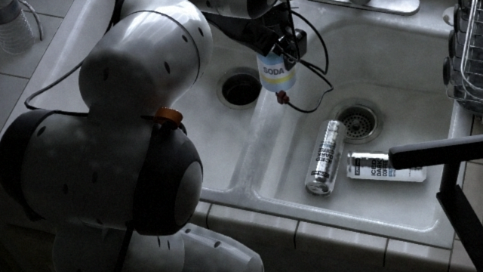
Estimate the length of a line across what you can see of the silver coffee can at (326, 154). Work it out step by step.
Real size: about 16.1 cm
Edges: (316, 196), (335, 119)
Size in the image = sqrt((335 - 316)^2 + (196 - 119)^2) = 79 px
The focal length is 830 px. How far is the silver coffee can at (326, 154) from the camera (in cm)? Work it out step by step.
Depth = focal length * real size / size in the image = 830 * 16.1 / 79 = 169.2 cm
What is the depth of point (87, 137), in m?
0.854
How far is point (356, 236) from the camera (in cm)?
139.3
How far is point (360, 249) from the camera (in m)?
1.381
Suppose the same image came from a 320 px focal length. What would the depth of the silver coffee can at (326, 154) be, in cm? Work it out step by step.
Depth = focal length * real size / size in the image = 320 * 16.1 / 79 = 65.2 cm
